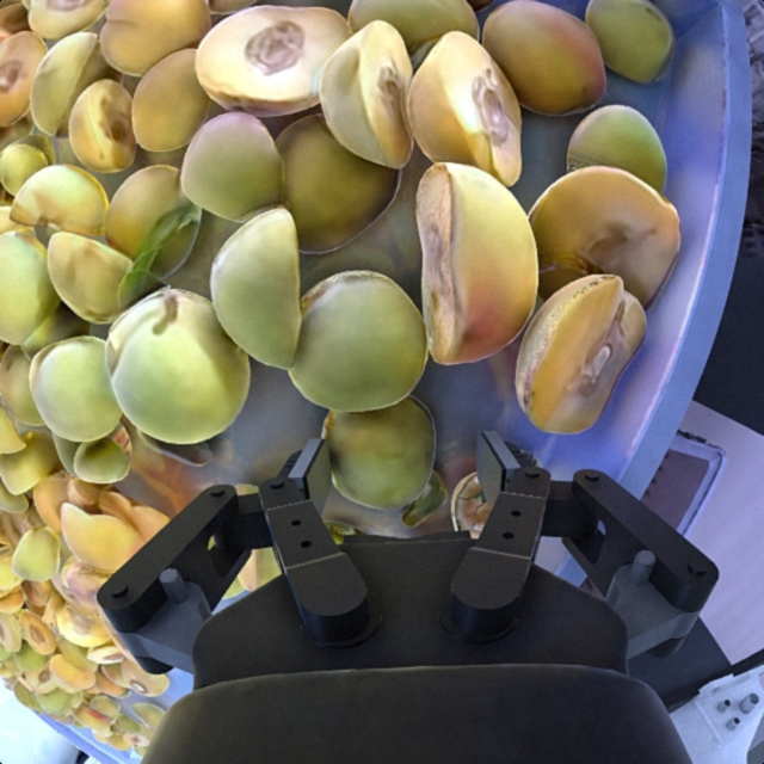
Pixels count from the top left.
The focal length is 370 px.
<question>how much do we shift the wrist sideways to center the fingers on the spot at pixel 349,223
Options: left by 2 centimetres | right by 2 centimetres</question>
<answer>left by 2 centimetres</answer>
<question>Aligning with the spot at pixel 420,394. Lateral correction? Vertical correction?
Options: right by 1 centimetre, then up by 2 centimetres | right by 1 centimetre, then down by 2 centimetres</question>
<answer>right by 1 centimetre, then up by 2 centimetres</answer>
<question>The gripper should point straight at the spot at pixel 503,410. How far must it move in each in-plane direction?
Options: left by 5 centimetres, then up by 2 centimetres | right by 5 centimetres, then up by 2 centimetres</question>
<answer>right by 5 centimetres, then up by 2 centimetres</answer>
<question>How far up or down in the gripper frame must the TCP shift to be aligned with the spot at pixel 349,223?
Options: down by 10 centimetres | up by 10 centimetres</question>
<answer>up by 10 centimetres</answer>
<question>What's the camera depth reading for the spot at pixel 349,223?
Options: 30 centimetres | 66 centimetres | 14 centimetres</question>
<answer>14 centimetres</answer>
